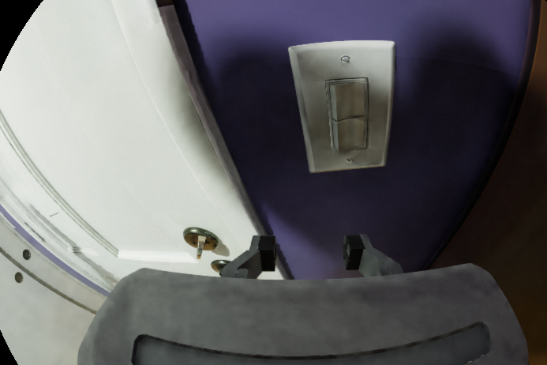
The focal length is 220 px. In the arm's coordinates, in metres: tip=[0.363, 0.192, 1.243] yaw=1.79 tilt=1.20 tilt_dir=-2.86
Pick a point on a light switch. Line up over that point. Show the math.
Light switch: pixel (329, 67)
Spot straight below the gripper: (331, 345)
Gap right in the picture ≈ 0.028 m
Gap up in the picture ≈ 0.090 m
Picture right, in the arm's axes = (cos(yaw), sin(yaw)) = (cos(1.79), sin(1.79)) = (-0.217, 0.976)
Picture up, in the arm's axes = (-sin(yaw), cos(yaw)) = (-0.976, -0.217)
Move = gap right × picture right + gap up × picture up = 0.028 × (-0.217, 0.976) + 0.090 × (-0.976, -0.217) = (-0.094, 0.008) m
New position = tip + move = (0.363, 0.192) + (-0.094, 0.008) = (0.269, 0.200) m
Length of the move = √((-0.094)² + 0.008²) = 0.094 m
Lined up before moving (within 0.02 m)? 0.094 ≥ 0.02, so no
